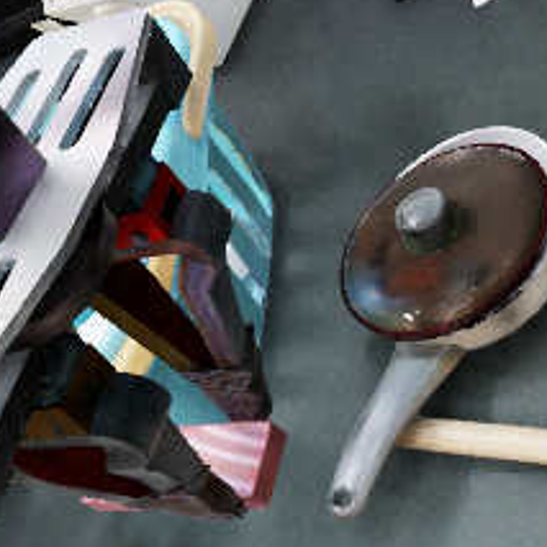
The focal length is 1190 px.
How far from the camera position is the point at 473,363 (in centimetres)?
55.4

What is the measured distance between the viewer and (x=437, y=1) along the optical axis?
0.72 metres

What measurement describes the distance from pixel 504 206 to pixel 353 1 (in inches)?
11.39

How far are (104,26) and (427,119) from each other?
35.4 cm

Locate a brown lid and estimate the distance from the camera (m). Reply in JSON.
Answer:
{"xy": [471, 222], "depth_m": 0.538}

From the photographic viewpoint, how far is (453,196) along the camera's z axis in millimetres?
556

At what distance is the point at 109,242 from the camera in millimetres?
284

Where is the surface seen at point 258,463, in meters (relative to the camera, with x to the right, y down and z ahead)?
(-0.004, 0.057, 0.358)

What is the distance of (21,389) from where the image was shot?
0.27m

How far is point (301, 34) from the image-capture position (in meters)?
0.79

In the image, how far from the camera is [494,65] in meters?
0.65

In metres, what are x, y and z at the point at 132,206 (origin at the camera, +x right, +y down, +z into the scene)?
(-0.037, -0.018, 0.321)

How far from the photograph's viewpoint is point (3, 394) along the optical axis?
272mm

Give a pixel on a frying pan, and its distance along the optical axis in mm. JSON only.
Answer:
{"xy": [430, 358], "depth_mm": 535}
